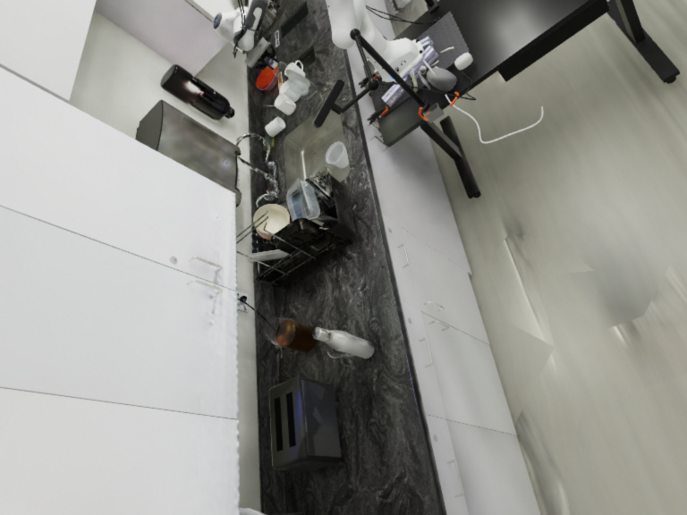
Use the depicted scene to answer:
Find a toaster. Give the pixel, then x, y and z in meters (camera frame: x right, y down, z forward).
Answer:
(294,449), at (-0.152, 0.597, 1.497)

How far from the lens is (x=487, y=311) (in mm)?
2370

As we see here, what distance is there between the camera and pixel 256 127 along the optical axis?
2630mm

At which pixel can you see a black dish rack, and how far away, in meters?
[292,265], 2.017 meters

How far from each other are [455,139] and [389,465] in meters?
1.92

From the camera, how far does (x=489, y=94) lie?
2833 millimetres

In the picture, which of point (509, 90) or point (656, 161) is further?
point (509, 90)

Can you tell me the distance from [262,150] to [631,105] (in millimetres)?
1815

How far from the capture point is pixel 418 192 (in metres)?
2.40

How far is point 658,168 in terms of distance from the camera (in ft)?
6.80

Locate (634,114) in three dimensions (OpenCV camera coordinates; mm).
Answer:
(1347, -660, 2224)

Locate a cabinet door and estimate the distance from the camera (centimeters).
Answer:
[436,232], 235.7 centimeters

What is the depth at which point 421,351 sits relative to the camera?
66.25 inches

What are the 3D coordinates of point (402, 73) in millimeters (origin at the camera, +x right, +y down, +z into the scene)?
(260, -816, 2134)

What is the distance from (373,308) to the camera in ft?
5.65

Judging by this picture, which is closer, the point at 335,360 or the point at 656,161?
the point at 335,360

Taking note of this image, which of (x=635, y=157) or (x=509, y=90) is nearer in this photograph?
(x=635, y=157)

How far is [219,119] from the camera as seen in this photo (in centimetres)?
236.3

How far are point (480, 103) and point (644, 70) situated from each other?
843mm

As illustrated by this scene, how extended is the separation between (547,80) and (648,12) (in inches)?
20.49
